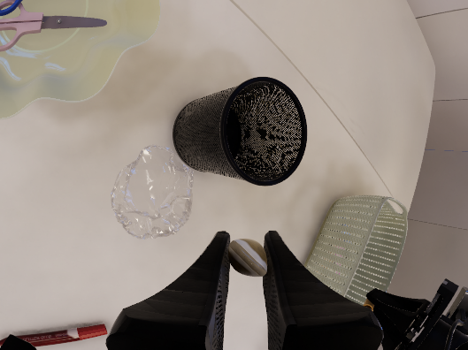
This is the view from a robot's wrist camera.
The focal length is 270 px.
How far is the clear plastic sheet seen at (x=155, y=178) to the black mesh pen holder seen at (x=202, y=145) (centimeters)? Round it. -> 6 cm
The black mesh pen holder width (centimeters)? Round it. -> 8 cm
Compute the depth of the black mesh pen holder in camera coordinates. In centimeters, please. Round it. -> 21 cm
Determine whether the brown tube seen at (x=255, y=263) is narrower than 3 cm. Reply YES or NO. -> YES
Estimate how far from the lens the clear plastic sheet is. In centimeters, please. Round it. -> 24 cm
